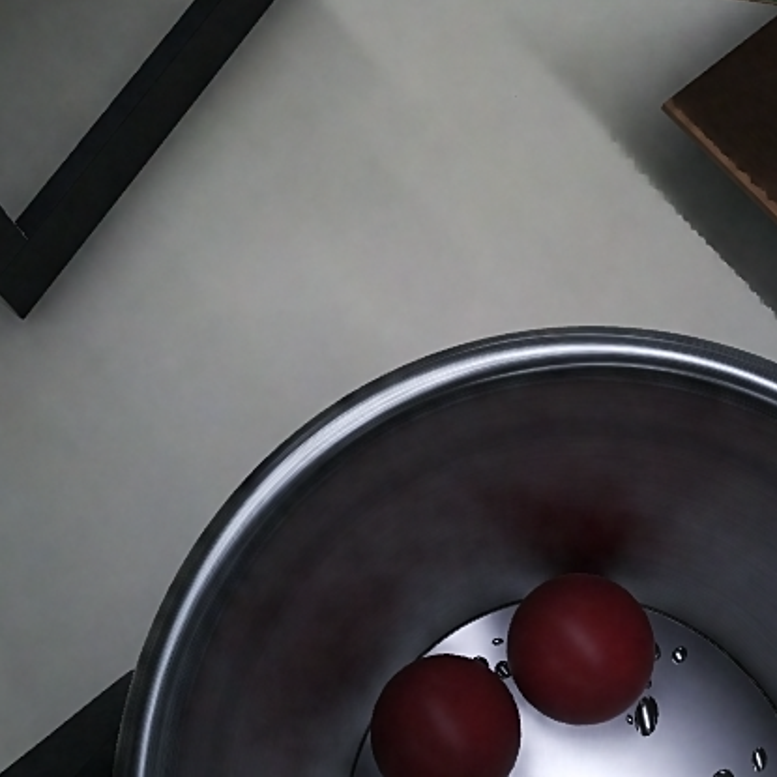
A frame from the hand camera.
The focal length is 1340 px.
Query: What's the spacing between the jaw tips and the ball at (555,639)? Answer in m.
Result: 0.024 m in a straight line.
